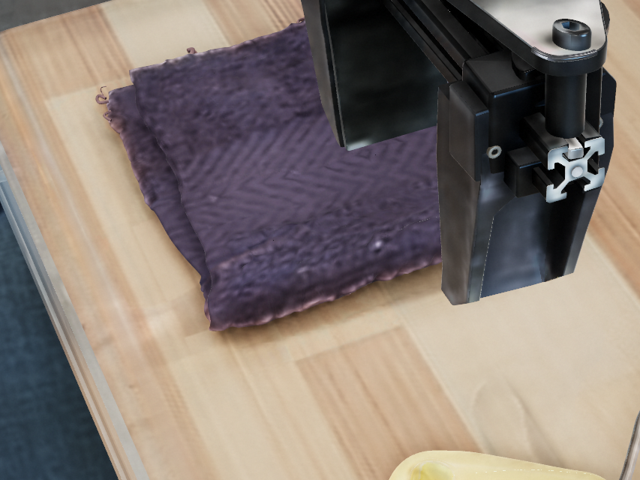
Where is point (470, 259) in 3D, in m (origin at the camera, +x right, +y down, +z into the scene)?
(0.026, 0.003, 0.301)

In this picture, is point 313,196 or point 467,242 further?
point 313,196

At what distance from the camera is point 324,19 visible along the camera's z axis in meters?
0.336

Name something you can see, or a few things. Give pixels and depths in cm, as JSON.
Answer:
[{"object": "silver metal pan", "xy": [629, 459], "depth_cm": 38.3}]

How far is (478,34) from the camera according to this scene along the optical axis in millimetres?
304

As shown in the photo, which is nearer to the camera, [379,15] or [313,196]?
[379,15]

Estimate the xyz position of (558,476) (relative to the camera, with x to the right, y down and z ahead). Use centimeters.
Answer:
(5.4, 5.4, 39.6)

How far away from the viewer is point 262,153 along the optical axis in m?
0.491

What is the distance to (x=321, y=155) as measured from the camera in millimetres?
489

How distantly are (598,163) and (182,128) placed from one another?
0.232 m

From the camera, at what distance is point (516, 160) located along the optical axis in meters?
0.282

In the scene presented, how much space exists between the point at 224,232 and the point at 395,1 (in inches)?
6.19

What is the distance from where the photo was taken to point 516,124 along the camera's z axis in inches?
11.05

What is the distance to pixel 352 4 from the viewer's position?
1.099 ft

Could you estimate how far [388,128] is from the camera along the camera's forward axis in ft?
1.168

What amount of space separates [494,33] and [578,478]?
154mm

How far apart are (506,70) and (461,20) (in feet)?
0.102
